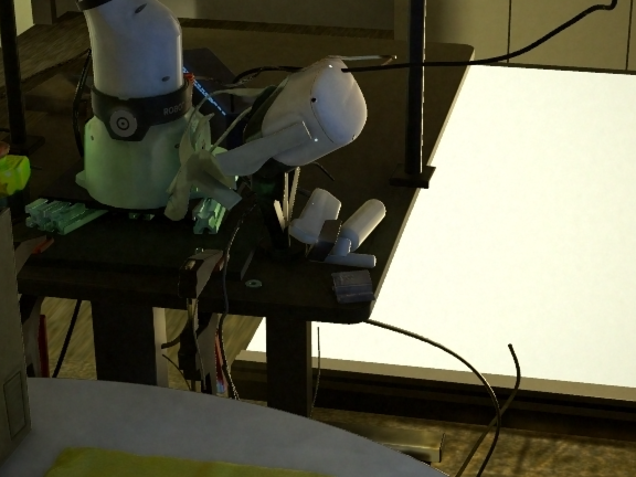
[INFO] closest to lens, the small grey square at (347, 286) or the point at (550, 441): the small grey square at (347, 286)
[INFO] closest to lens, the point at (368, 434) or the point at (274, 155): the point at (274, 155)
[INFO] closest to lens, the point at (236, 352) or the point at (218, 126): the point at (218, 126)
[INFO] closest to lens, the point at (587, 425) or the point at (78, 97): the point at (78, 97)
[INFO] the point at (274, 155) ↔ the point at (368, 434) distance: 4 ft
